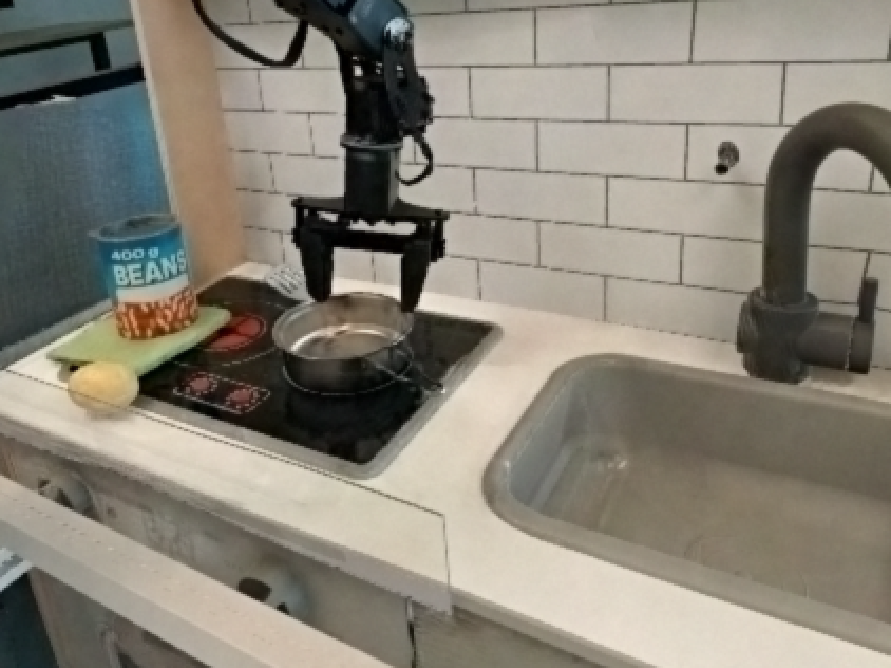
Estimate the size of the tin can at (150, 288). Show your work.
True span ~ 7.6 cm
Edge pixels: (140, 239), (160, 336)
Apparent span = sqrt((160 - 140)**2 + (336 - 239)**2) = 99 px
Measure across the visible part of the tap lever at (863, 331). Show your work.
True span ~ 5.7 cm
Edge pixels: (857, 374), (871, 277)
Apparent span = sqrt((871 - 857)**2 + (374 - 277)**2) = 98 px
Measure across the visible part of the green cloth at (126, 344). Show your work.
True span ~ 11.7 cm
Edge pixels: (53, 349), (202, 339)
Apparent span = sqrt((202 - 53)**2 + (349 - 339)**2) = 149 px
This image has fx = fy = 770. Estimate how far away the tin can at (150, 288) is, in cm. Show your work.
Distance from the camera = focal length * true span / apparent span = 770 * 7.6 / 99 = 59.1 cm
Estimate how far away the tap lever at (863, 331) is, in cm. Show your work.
Distance from the camera = focal length * true span / apparent span = 770 * 5.7 / 98 = 44.8 cm
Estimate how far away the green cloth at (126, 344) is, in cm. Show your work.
Distance from the camera = focal length * true span / apparent span = 770 * 11.7 / 149 = 60.5 cm
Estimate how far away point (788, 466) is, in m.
0.462
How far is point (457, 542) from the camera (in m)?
0.371
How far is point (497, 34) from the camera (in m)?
0.530
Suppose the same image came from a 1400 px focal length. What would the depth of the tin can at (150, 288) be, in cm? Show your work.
Distance from the camera = focal length * true span / apparent span = 1400 * 7.6 / 99 = 107.5 cm
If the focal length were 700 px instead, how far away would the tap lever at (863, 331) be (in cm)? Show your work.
Distance from the camera = focal length * true span / apparent span = 700 * 5.7 / 98 = 40.7 cm
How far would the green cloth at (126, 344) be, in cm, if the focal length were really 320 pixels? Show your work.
Distance from the camera = focal length * true span / apparent span = 320 * 11.7 / 149 = 25.1 cm
